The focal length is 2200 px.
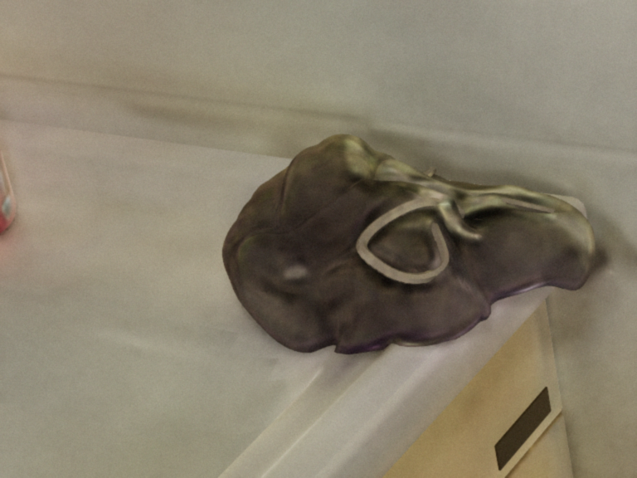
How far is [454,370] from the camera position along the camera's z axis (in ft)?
3.589

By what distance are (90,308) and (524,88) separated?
271 millimetres

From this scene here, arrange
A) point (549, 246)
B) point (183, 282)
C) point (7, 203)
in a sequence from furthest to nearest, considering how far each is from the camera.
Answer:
point (7, 203), point (183, 282), point (549, 246)

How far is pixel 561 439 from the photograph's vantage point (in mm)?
1269

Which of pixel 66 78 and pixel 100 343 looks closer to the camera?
pixel 100 343

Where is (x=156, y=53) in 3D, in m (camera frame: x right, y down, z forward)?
(-0.096, -0.110, 1.308)

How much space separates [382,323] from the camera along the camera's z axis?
3.621 ft

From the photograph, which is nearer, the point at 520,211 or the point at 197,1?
the point at 520,211

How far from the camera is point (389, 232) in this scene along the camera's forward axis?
43.65 inches

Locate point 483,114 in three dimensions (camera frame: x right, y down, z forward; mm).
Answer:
(89, -67, 1194)

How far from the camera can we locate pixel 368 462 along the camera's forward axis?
1.038 meters

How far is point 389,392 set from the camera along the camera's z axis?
1.056m

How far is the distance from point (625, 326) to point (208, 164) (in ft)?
0.877

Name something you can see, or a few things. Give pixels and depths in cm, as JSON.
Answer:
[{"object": "dark brown cloth", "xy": [388, 231], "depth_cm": 110.9}]

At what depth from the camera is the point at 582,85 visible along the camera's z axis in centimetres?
114.7

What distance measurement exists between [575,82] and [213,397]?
0.254m

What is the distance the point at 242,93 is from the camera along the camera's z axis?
1285mm

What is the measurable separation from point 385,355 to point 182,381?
15.1 cm
